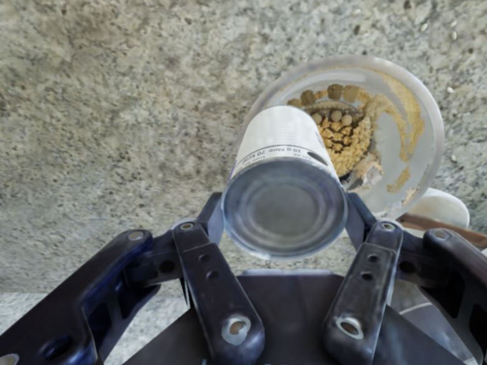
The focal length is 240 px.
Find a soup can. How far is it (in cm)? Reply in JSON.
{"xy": [293, 218], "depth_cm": 14.5}
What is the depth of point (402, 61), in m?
0.310
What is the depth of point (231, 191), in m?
0.136
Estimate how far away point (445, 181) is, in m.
0.388
